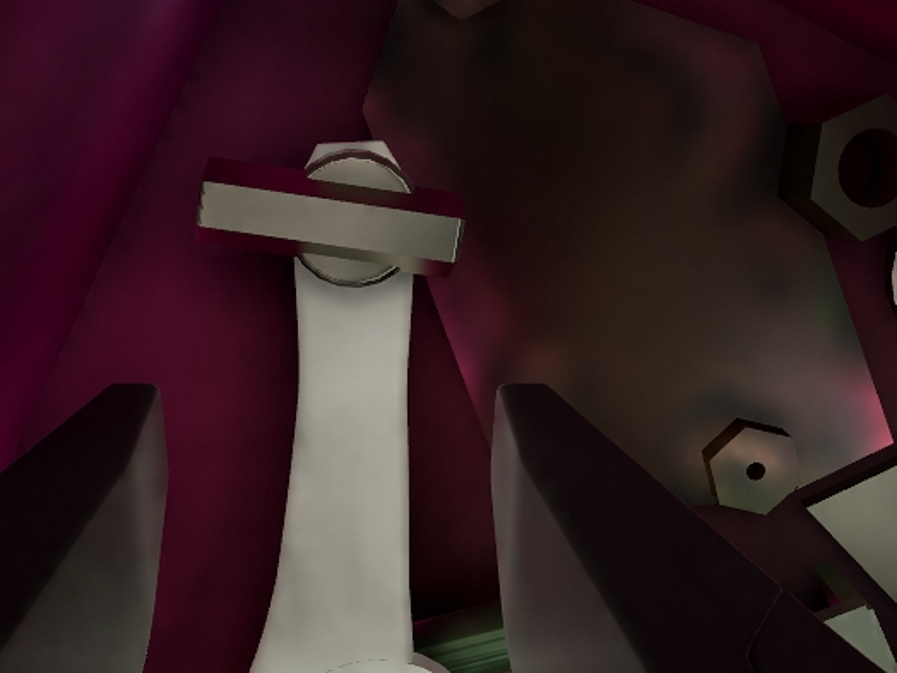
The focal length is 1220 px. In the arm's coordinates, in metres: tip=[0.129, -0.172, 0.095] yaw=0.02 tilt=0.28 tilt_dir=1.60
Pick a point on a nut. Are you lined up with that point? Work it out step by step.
Nut: pixel (867, 119)
Going straight down, the gripper lands at: (330, 406)
Offset right in the image ≈ 0.051 m
Offset up in the image ≈ 0.026 m
Image right, in the arm's axes = (cos(yaw), sin(yaw)) = (cos(0.02), sin(0.02)) = (1.000, 0.020)
Image up, in the arm's axes = (-sin(yaw), cos(yaw)) = (-0.020, 1.000)
Move = offset right · image right + offset up · image up = 0.051 · (1.000, 0.020) + 0.026 · (-0.020, 1.000) = (0.050, 0.027) m
New position = tip + move = (0.129, -0.172) + (0.050, 0.027) = (0.179, -0.145) m
Length of the move = √(0.050² + 0.027²) = 0.057 m
Lined up (within 0.02 m)? 0.057 ≥ 0.02, so no
